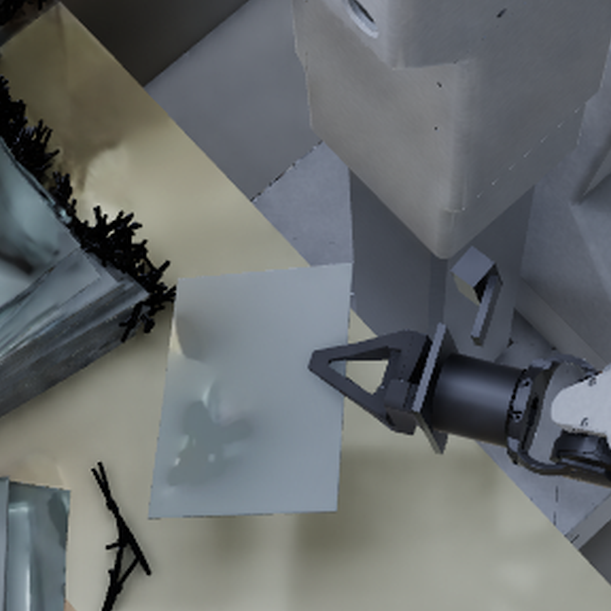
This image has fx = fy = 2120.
(1) Please work out how wide the single flat bag near (228, 334) is.
Solution: Approx. 13 cm.
